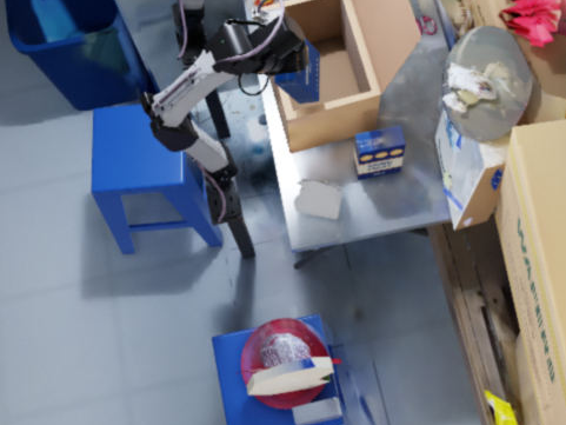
Depth estimate for the small white tuft @ x=451, y=101, please.
1. 0.8 feet
2. 5.0 feet
3. 2.7 feet
4. 1.4 feet
Answer:
2
what is distance of the shallow dish @ x=267, y=329 to the camera
1. 6.3 feet
2. 13.2 feet
Answer:
1
Please give distance of the red paper fan @ x=535, y=33 from the cream slab @ x=278, y=377.
1. 3.0 feet
2. 1.7 feet
Answer:
1
What's the range from the camera to the blue stool @ x=127, y=145?
1. 27.6 feet
2. 7.1 feet
3. 54.6 feet
4. 14.0 feet
Answer:
2
what's the gap in depth from the red paper fan @ x=535, y=33 to pixel x=234, y=345
1. 0.6 feet
2. 0.3 feet
3. 0.1 feet
4. 1.2 feet
Answer:
4
What depth does the camera see pixel x=48, y=57 at?
1. 7.8 feet
2. 3.7 feet
Answer:
1
